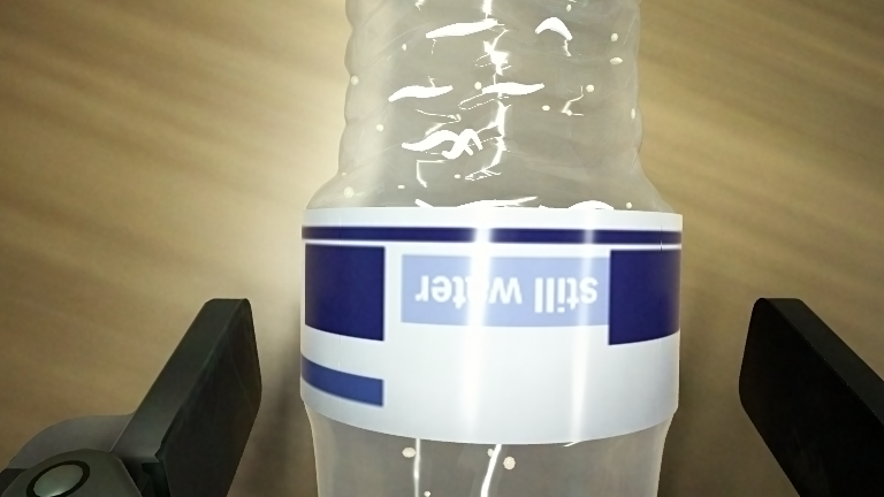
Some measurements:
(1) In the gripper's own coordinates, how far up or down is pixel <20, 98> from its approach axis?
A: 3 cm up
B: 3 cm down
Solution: A
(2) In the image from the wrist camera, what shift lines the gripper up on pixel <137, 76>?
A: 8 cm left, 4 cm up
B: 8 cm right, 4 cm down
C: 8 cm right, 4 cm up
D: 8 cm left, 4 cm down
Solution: A
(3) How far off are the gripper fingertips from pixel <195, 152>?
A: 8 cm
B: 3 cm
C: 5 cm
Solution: A
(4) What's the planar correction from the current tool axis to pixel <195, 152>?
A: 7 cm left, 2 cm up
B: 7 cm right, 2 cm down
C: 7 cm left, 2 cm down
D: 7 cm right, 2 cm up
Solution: A
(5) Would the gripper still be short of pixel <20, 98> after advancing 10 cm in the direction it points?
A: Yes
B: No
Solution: B
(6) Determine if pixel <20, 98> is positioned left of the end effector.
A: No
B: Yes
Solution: B
